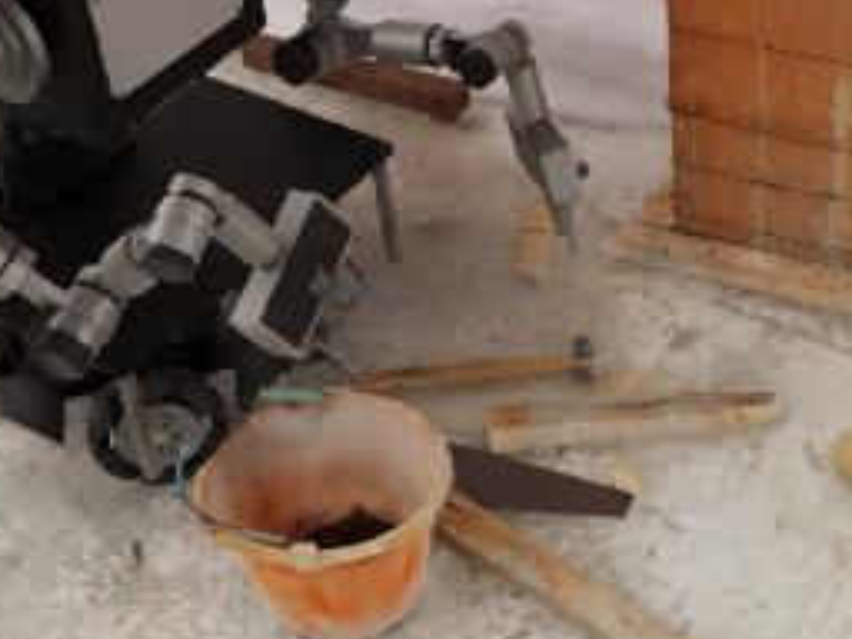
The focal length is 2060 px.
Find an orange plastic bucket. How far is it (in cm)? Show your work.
Pixel: (344, 607)
Edges: (260, 413), (419, 596)
Size in pixels = √((419 - 260)² + (596 - 413)²) = 242 px
Actual size ≈ 28.7 cm
Distance from the camera = focal length · actual size / size in pixels = 2060 · 28.7 / 242 = 244.3 cm
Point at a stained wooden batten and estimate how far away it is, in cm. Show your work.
Pixel: (524, 421)
Edges: (489, 430), (778, 409)
Size in pixels = √((778 - 489)² + (430 - 409)²) = 290 px
Actual size ≈ 37.5 cm
Distance from the camera = focal length · actual size / size in pixels = 2060 · 37.5 / 290 = 266.4 cm
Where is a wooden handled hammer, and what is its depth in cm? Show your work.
Pixel: (361, 384)
Edges: (369, 370), (598, 358)
Size in pixels = √((598 - 369)² + (370 - 358)²) = 229 px
Actual size ≈ 30.8 cm
Distance from the camera = focal length · actual size / size in pixels = 2060 · 30.8 / 229 = 277.1 cm
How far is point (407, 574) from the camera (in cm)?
238.7
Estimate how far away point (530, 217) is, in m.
3.023
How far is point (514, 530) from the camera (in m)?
2.514
